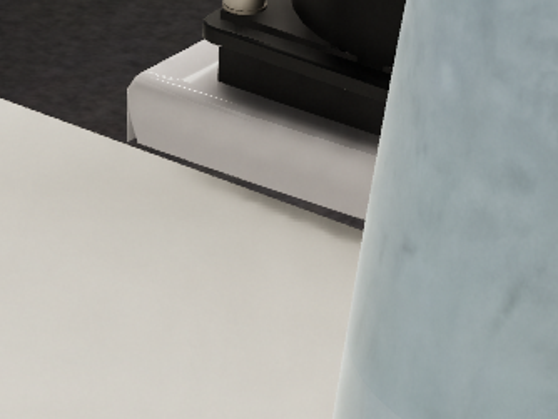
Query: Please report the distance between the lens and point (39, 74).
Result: 237.9 cm
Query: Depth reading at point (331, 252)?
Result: 63.5 cm
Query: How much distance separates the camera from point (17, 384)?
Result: 58.8 cm
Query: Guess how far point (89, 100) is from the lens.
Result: 234.5 cm
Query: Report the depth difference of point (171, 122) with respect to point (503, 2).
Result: 31.3 cm
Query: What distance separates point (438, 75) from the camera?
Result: 37.1 cm
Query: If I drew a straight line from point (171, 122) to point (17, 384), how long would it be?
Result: 10.3 cm
